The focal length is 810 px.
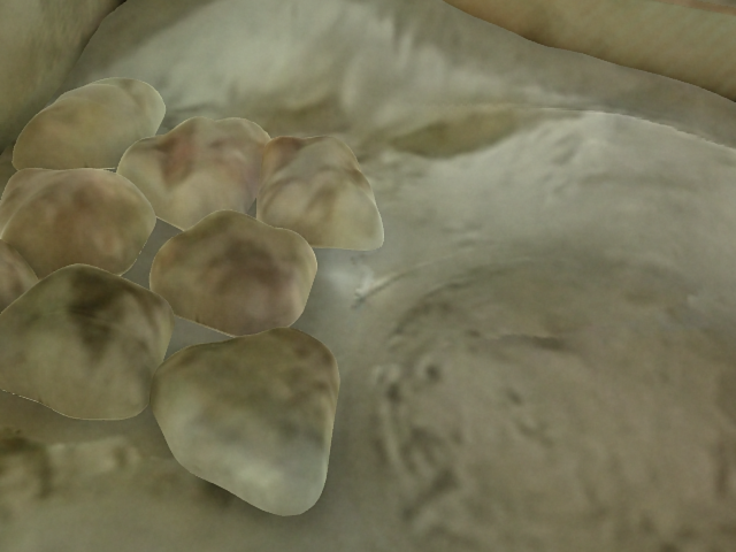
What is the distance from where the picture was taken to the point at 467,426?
0.219m

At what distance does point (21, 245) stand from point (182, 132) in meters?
0.064

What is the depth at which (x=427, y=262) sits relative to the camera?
0.877 ft

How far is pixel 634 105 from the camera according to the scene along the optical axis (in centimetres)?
31.0

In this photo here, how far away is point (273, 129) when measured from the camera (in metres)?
0.312

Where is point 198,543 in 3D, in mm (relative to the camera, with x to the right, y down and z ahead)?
(-39, 62, 188)

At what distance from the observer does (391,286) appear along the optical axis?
0.257 m

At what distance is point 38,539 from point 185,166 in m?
0.119

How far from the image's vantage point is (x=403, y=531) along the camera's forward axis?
0.196 meters

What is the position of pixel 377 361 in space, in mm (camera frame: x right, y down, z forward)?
(3, 25, 233)

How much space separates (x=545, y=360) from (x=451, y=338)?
2.8 cm

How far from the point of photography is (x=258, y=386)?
0.638ft

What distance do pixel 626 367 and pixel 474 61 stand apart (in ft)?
0.448

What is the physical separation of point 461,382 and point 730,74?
17.6cm

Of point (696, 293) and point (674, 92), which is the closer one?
point (696, 293)

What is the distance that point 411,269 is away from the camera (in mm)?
264

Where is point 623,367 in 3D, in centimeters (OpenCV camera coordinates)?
(7.7, 2.7, 24.4)

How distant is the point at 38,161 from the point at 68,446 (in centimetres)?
10.9

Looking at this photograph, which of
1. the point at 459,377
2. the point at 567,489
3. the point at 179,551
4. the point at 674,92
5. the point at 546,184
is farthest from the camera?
the point at 674,92

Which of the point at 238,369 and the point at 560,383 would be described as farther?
the point at 560,383

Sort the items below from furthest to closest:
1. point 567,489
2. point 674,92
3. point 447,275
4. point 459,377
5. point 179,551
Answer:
1. point 674,92
2. point 447,275
3. point 459,377
4. point 567,489
5. point 179,551

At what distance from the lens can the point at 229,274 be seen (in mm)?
224
